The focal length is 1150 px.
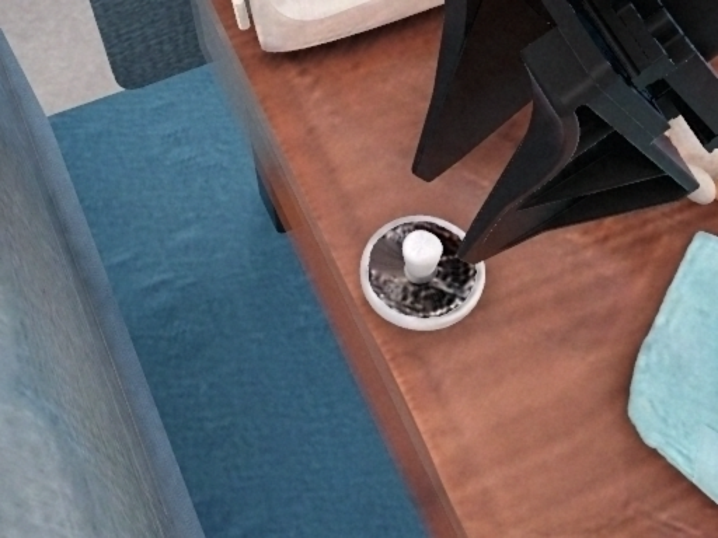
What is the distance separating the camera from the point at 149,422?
58.6 cm

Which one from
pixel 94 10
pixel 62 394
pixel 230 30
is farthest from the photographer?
pixel 94 10

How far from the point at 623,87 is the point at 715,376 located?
0.537 ft

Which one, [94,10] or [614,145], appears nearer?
[614,145]

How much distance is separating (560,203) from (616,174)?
0.029 m

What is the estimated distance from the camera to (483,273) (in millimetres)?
419

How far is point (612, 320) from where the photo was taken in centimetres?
43.0

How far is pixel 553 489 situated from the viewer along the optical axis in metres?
0.399

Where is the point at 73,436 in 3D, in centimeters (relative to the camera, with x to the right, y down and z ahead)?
(-9.2, 5.4, 37.0)

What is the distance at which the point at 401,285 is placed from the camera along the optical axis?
1.372 ft

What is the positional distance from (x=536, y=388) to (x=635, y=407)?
4.0 cm

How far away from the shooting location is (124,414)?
0.485 m

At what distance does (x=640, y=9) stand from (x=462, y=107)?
9.7cm

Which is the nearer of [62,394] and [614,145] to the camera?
[614,145]

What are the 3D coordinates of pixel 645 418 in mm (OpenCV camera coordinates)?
(97, 50, 386)

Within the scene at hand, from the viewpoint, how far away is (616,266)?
0.440 metres

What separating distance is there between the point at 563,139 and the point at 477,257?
9.4 cm

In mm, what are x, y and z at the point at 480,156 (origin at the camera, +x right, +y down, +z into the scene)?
(49, -46, 465)

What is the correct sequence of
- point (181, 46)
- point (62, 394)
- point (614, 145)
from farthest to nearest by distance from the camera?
1. point (181, 46)
2. point (62, 394)
3. point (614, 145)

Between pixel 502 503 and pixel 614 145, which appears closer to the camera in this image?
pixel 614 145

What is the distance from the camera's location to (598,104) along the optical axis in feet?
0.931

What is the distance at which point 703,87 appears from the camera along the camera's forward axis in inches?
12.32

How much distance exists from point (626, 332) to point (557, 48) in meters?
0.172
